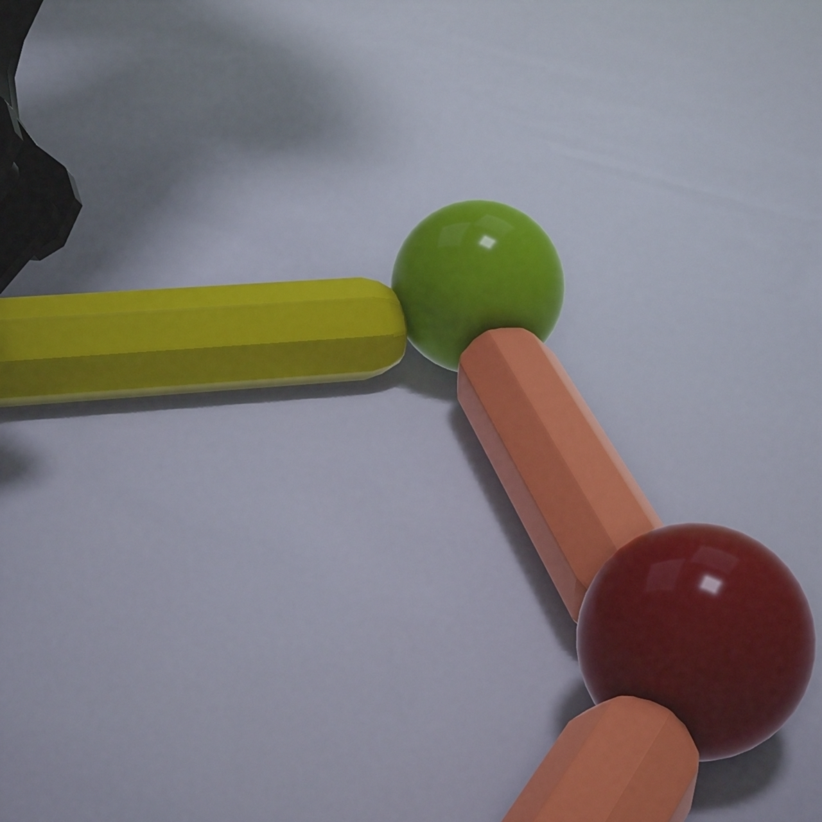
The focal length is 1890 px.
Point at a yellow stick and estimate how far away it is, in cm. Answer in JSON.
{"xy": [186, 321], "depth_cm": 34.6}
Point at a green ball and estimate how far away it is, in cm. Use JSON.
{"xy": [483, 279], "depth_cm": 35.1}
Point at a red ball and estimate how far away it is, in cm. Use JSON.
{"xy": [710, 664], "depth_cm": 25.4}
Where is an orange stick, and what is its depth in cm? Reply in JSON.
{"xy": [511, 410], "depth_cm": 32.8}
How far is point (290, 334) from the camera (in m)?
0.351
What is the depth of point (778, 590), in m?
0.260
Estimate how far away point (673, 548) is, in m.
0.263
